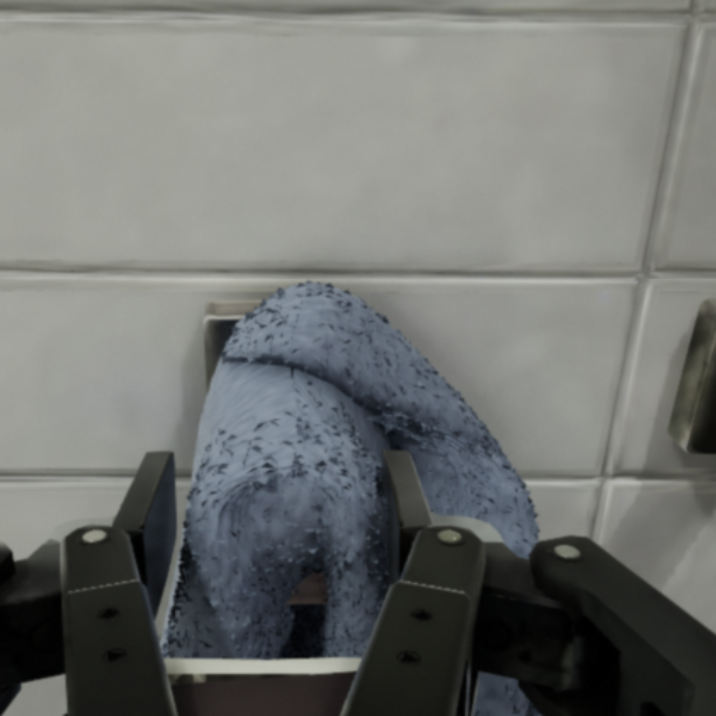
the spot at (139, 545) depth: 14.2 centimetres
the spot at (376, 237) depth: 22.9 centimetres
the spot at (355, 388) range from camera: 20.2 centimetres
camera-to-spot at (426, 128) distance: 21.6 centimetres
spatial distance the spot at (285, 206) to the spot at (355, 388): 6.0 centimetres
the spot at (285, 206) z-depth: 22.3 centimetres
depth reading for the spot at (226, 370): 20.1 centimetres
